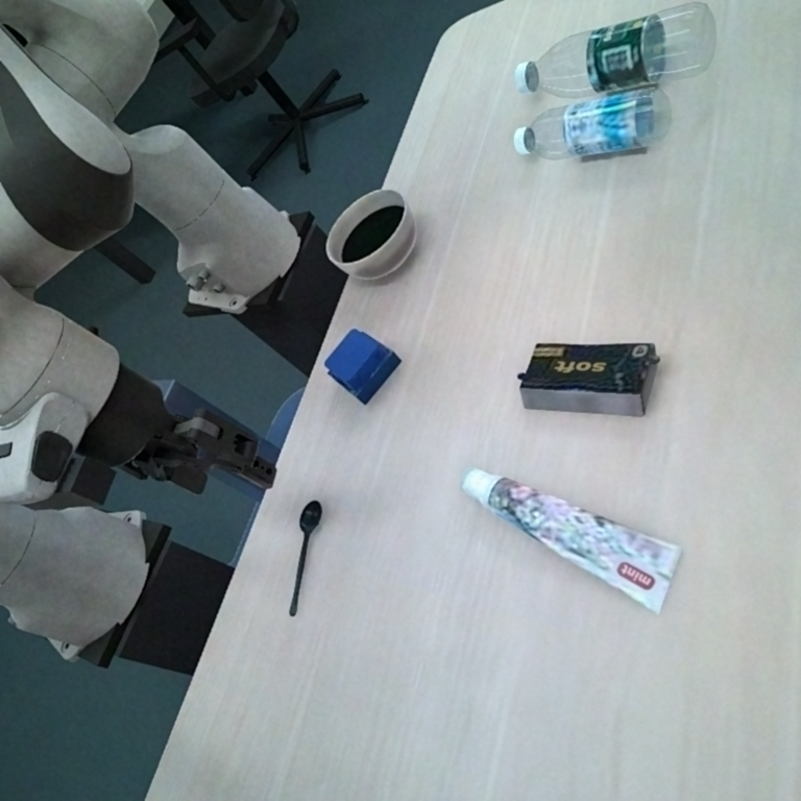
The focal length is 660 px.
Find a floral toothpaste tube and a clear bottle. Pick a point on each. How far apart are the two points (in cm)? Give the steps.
Floral toothpaste tube: at (614, 543), depth ≈ 49.3 cm
Clear bottle: at (669, 58), depth ≈ 67.8 cm
Offset in the image plane ≈ 47.6 cm
Depth offset = 67.8 - 49.3 = 18.5 cm
Total distance = √(offset in the image plane² + depth offset²) = √(47.6² + 18.5²) = 51.1 cm
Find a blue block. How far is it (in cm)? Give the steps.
Pixel: (370, 365)
Edge pixels: (338, 344), (384, 382)
Size in pixels = √((384 - 338)² + (382 - 344)²) = 60 px
True size ≈ 7.0 cm
Distance = focal length · true size / size in pixels = 660 · 7.0 / 60 = 77.0 cm
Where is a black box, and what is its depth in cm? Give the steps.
Pixel: (585, 389)
Edge pixels: (520, 380), (653, 380)
Size in pixels = 653 - 520 = 133 px
True size ≈ 11.4 cm
Distance = focal length · true size / size in pixels = 660 · 11.4 / 133 = 56.6 cm
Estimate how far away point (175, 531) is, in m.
1.95
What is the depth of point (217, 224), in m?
0.88
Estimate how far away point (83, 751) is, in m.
1.70
